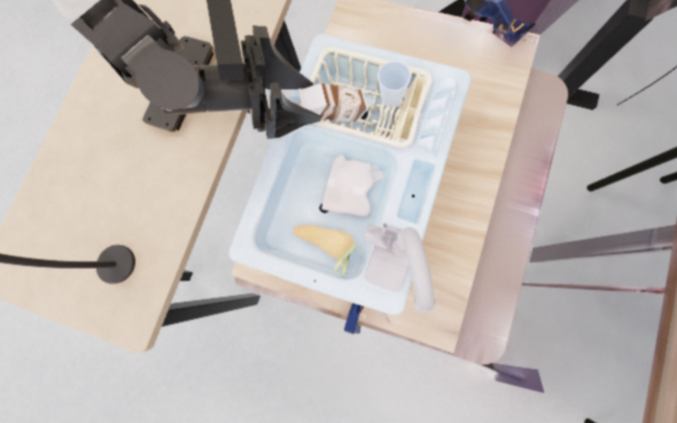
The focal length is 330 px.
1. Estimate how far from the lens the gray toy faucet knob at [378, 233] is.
About 16.9in.
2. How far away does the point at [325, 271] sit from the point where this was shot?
I'd say 19.5in.
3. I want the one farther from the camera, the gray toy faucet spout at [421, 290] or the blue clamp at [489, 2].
Probably the blue clamp.
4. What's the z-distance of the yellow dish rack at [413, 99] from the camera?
Approximately 21.7in.
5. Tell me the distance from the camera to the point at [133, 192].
It's 26.0in away.
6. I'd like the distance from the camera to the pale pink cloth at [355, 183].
About 21.3in from the camera.
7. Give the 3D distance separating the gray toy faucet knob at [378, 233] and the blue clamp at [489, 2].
I'd say 17.7in.
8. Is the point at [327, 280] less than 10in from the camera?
no
